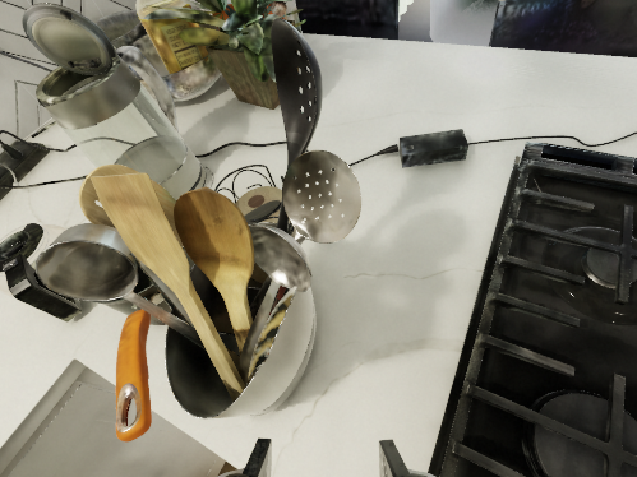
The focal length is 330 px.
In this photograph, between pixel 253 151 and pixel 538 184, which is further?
pixel 253 151

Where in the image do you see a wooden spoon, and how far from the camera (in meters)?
(203, 208), 0.245 meters

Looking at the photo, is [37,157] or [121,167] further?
[37,157]

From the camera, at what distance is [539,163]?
19.79 inches

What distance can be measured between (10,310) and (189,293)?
514 mm

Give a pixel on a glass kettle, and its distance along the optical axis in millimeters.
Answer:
(102, 112), 478 millimeters

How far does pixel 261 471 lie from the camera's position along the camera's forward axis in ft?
0.464

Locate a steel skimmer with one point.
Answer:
[317, 161]

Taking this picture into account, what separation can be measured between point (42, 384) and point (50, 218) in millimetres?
358

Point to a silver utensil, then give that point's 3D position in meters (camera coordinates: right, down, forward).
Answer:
[262,348], at (-0.039, 0.077, 0.233)

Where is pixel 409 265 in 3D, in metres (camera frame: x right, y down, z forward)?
(0.133, 0.040, 0.485)

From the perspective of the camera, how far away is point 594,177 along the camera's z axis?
18.67 inches

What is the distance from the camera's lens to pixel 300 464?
0.373 meters

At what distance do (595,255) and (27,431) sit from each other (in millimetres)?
818

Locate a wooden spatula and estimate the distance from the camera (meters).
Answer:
(144, 212), 0.235 meters

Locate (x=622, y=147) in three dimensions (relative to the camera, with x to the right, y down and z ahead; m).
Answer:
(0.494, -0.148, 0.532)

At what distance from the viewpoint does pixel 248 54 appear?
615 millimetres

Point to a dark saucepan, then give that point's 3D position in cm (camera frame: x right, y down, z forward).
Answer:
(127, 380), at (-17.6, 13.1, 31.0)

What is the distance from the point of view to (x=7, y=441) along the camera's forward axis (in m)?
0.453

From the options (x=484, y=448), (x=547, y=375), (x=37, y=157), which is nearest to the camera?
(x=484, y=448)

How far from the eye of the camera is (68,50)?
0.486 m

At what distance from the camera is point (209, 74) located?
2.567ft

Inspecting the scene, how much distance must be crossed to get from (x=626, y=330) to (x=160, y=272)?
0.533 m
